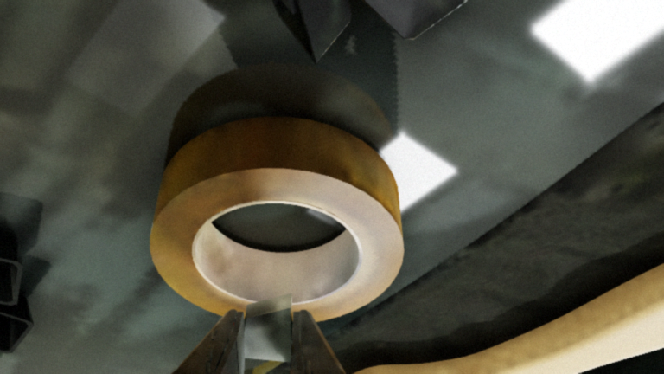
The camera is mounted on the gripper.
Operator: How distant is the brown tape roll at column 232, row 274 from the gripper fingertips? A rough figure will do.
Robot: 1 inch.
